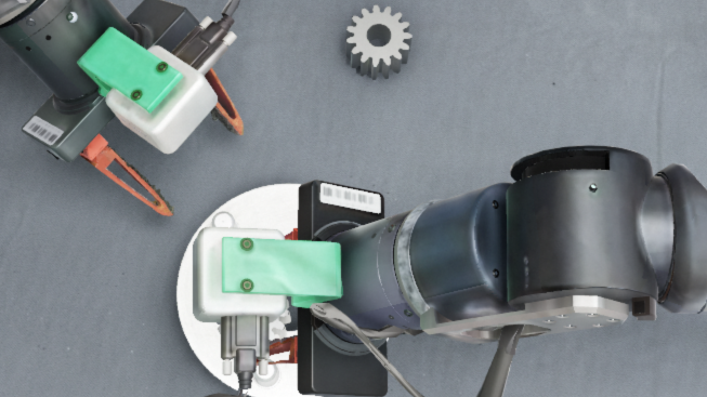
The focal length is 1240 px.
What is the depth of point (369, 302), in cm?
58.7
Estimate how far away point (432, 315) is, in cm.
56.1
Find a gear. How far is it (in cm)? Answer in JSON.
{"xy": [358, 31], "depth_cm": 79.0}
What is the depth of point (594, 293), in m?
0.501
